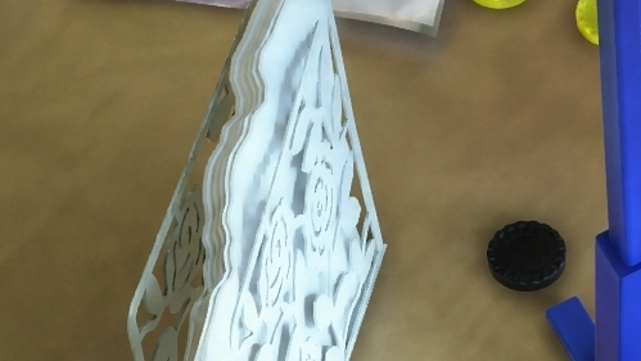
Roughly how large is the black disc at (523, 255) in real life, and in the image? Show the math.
Actual span ≈ 3.1 cm
Opposite edges: (486, 255), (566, 255)
Apparent span = 566 − 486 = 80 px
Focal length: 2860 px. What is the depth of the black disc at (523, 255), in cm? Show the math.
Depth = focal length × actual span / apparent span = 2860 × 3.1 / 80 = 110.8 cm
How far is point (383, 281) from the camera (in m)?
1.127
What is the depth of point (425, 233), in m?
1.142
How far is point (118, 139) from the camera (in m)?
1.190
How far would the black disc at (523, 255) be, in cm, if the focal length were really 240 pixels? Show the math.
Depth = focal length × actual span / apparent span = 240 × 3.1 / 80 = 9.3 cm
